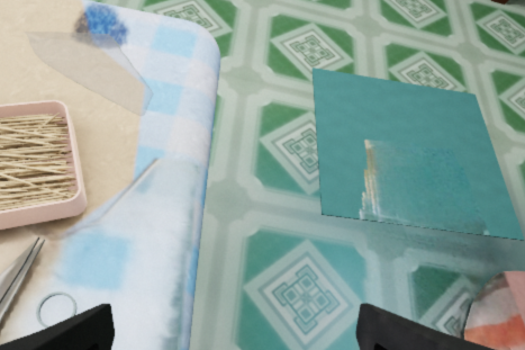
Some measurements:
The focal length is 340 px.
* **range to the clear flat sheet from gripper tips:** 23.5 centimeters.
* **range to point <23, 173> from gripper tips:** 17.0 centimeters.
* **range to point <8, 63> from gripper tips:** 26.7 centimeters.
